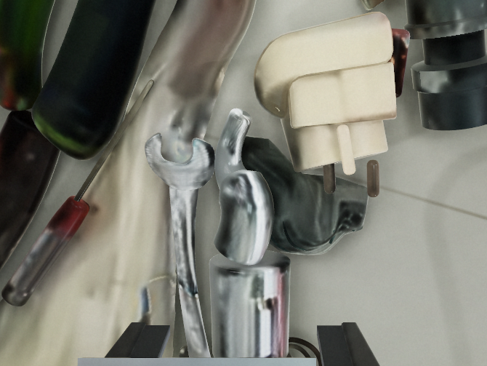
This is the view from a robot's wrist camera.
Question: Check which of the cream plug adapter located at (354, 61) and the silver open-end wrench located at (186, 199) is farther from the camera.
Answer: silver open-end wrench

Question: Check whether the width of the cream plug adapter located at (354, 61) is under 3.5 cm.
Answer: nope

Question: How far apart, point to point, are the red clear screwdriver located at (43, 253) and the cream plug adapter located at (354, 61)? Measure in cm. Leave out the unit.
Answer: 14

